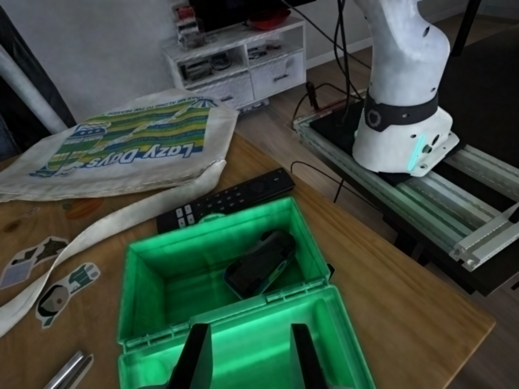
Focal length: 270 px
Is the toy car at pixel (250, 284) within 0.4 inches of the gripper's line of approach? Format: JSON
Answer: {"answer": false}
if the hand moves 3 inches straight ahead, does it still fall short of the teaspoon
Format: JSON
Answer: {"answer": true}
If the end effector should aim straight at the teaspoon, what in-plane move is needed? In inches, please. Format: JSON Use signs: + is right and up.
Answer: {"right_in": -5.7, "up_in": -3.3}
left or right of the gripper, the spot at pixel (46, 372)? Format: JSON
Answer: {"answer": "left"}
